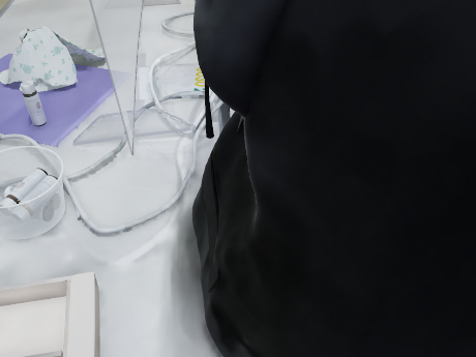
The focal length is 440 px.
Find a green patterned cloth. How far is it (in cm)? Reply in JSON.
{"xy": [33, 59], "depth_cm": 81.3}
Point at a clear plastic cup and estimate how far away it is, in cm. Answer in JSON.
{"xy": [30, 217], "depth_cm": 53.6}
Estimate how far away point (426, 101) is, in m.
0.163
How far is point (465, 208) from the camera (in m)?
0.185
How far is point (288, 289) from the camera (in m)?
0.305
